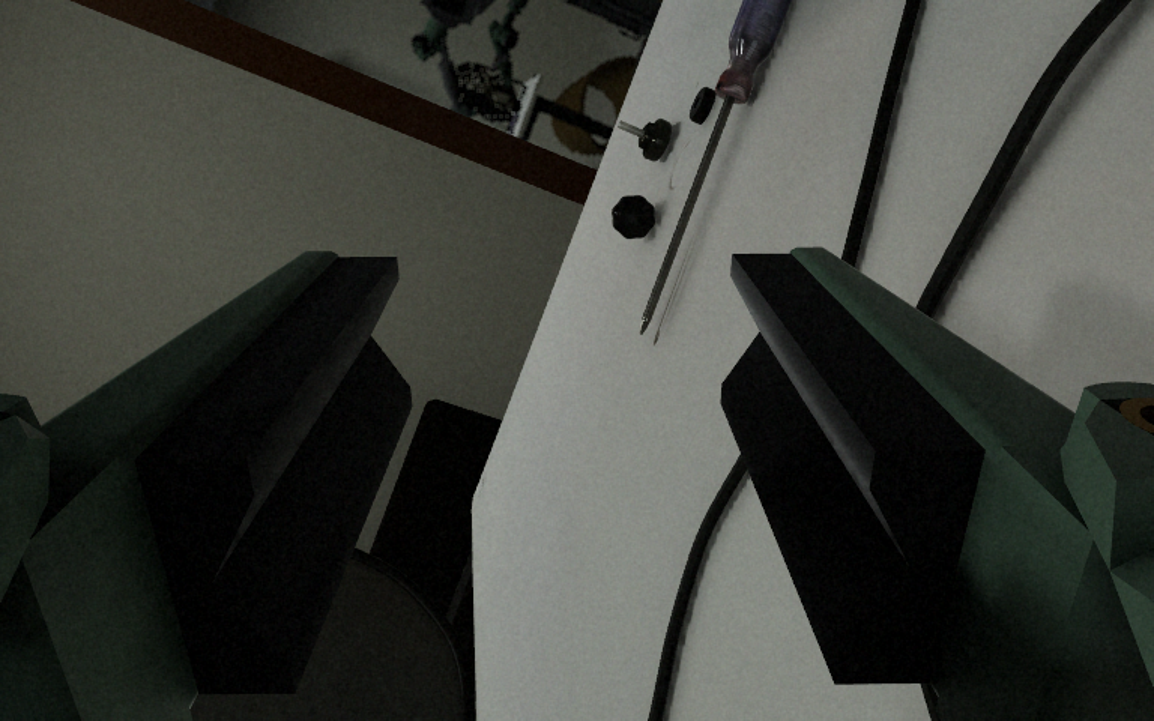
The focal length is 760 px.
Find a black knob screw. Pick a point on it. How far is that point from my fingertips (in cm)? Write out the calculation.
Where the fingertips would meet: pixel (565, 328), depth ~ 10.2 cm
Black knob screw: pixel (637, 224), depth ~ 45.8 cm
Forward = object depth - fingertip depth = 45.8 - 10.2 = 35.6 cm
Right of the fingertips ~ 3.8 cm
Down from the fingertips ~ -7.8 cm
Straight-line distance = sqrt(forward**2 + right**2 + down**2) = sqrt(35.6**2 + 3.8**2 + (-7.8)**2) = 36.6 cm
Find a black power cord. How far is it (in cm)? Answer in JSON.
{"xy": [1076, 51], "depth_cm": 16.0}
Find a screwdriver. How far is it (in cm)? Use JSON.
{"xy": [758, 21], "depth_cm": 35.8}
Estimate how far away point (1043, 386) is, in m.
0.15
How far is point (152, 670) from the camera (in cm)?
5.3
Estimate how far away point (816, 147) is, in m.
0.28
